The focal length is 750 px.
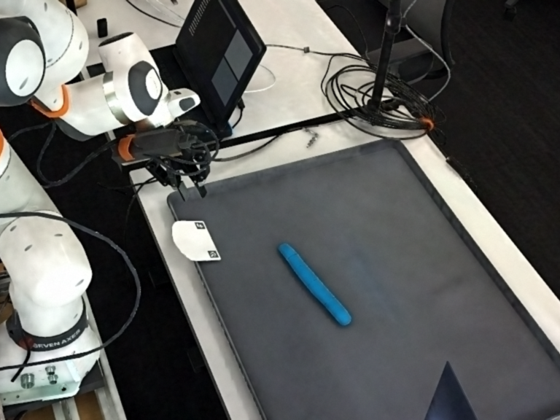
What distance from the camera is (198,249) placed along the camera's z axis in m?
1.647

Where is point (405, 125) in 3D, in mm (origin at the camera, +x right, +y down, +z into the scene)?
(326, -220, 1957)

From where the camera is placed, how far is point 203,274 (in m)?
1.621

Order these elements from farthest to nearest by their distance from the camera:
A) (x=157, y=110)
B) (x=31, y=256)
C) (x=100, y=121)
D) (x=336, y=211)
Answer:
1. (x=336, y=211)
2. (x=157, y=110)
3. (x=100, y=121)
4. (x=31, y=256)

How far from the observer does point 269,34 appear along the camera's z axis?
221.2 cm

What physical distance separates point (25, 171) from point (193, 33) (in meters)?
1.047

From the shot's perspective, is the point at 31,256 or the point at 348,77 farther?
the point at 348,77

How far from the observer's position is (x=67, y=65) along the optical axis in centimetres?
108.2

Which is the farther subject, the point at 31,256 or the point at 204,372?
the point at 204,372

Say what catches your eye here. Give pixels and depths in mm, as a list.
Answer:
- blue cylinder [340,310]: 1556 mm
- white flat plate [200,249]: 1651 mm

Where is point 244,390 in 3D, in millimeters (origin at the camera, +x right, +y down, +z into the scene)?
(-68, 346, 1448)

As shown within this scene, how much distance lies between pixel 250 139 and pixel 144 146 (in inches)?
23.04

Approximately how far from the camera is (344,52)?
2.178 metres

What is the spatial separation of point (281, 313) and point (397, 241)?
336 millimetres

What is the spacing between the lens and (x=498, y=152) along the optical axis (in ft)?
9.784

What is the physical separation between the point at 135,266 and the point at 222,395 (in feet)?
3.703

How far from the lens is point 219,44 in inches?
74.92

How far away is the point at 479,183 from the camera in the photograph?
2856mm
